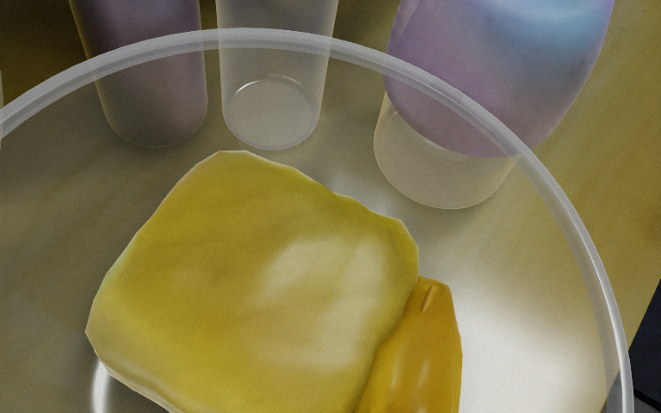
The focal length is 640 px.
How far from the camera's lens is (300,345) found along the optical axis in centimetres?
13.6

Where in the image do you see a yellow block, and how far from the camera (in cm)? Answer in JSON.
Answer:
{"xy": [237, 259], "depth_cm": 14.3}

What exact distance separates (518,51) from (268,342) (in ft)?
0.269

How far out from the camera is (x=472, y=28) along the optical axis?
0.137 metres

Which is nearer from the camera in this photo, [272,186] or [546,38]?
[546,38]

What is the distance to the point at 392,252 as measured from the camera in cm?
15.1

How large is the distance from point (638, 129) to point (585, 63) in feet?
0.309

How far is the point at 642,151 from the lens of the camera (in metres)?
0.219

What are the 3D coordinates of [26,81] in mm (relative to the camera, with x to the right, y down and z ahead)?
(-98, -40, 204)

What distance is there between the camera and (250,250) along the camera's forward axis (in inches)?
5.68

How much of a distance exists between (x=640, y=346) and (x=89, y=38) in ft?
2.071

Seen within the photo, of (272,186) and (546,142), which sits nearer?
(272,186)

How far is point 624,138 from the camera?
0.221 meters

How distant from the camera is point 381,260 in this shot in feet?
0.488

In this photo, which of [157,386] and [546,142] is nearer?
[157,386]

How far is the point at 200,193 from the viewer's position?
5.99 inches

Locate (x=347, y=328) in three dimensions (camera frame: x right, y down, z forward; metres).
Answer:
(0.004, 0.027, 0.140)
